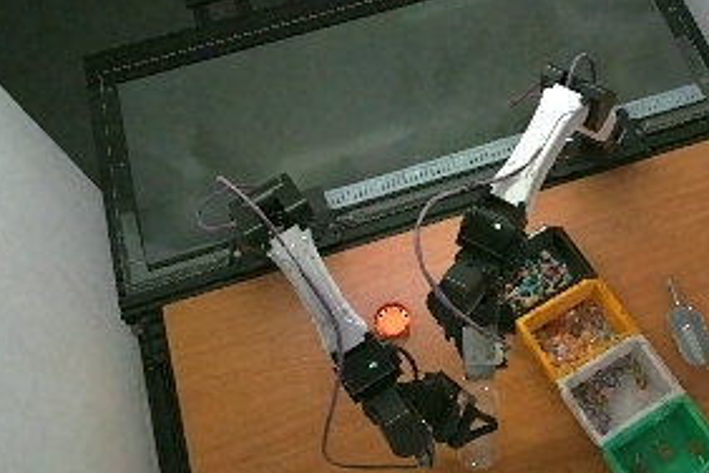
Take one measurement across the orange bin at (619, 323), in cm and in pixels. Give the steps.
Real span ≈ 12.0 cm
Edges: (558, 295), (594, 357)
Apparent span = √((594 - 558)² + (357 - 295)²) = 72 px
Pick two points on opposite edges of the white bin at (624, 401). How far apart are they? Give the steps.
Real span ≈ 12.0 cm
Edges: (598, 355), (639, 419)
Apparent span = √((639 - 598)² + (419 - 355)²) = 76 px
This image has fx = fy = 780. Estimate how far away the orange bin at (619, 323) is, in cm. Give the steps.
Depth = focal length × real span / apparent span = 780 × 12.0 / 72 = 130.0 cm
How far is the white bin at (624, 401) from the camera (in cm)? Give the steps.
Depth = focal length × real span / apparent span = 780 × 12.0 / 76 = 123.2 cm
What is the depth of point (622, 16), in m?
1.642
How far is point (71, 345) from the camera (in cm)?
116.8
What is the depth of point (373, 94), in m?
1.582
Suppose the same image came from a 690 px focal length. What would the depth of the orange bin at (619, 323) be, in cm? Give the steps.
Depth = focal length × real span / apparent span = 690 × 12.0 / 72 = 115.0 cm
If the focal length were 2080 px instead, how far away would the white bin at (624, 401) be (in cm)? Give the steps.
Depth = focal length × real span / apparent span = 2080 × 12.0 / 76 = 328.4 cm
